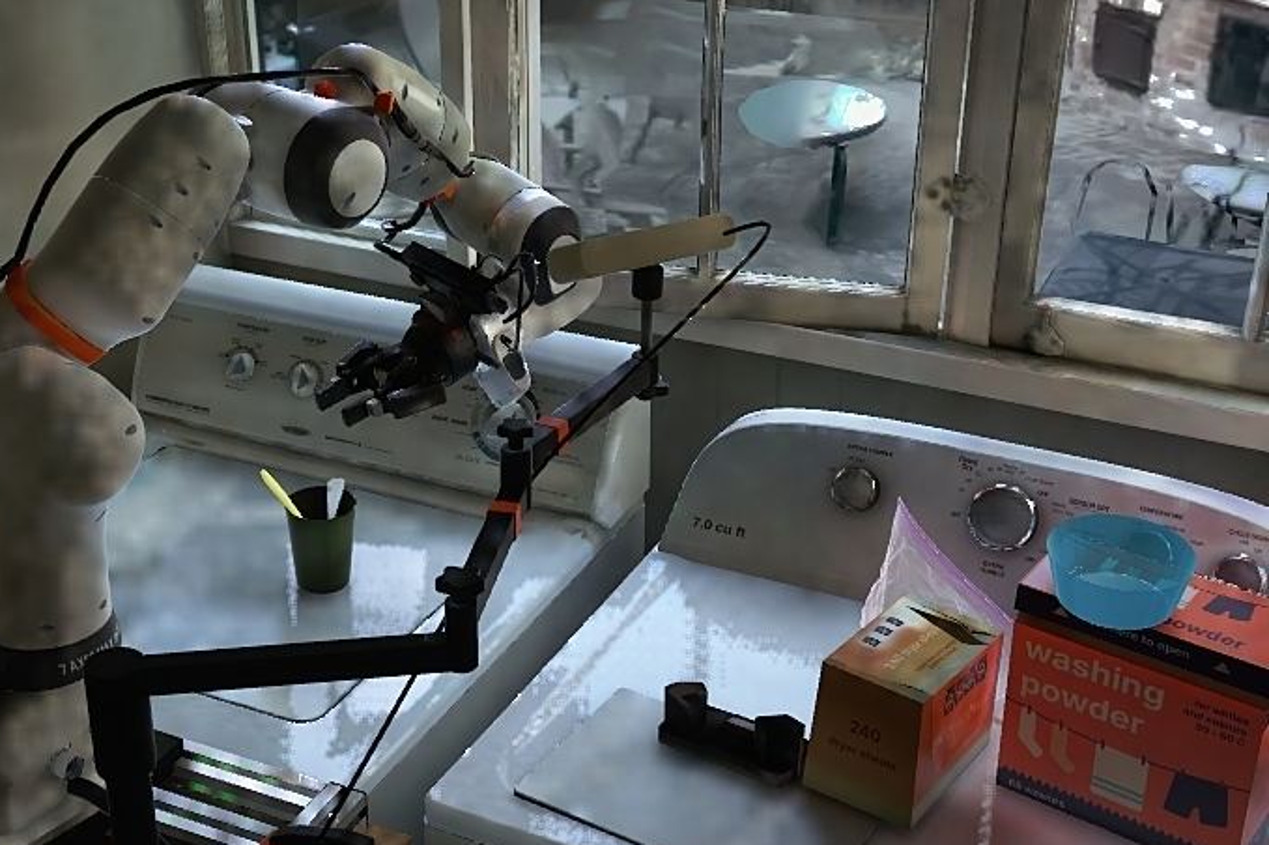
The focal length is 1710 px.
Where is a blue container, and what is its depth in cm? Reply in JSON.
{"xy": [1107, 591], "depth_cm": 136.8}
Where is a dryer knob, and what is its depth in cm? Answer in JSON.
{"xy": [997, 518], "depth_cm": 177.6}
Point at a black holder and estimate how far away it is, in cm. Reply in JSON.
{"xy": [755, 756], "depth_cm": 156.9}
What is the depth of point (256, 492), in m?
2.067
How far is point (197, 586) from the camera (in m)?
1.861
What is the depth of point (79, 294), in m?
1.377
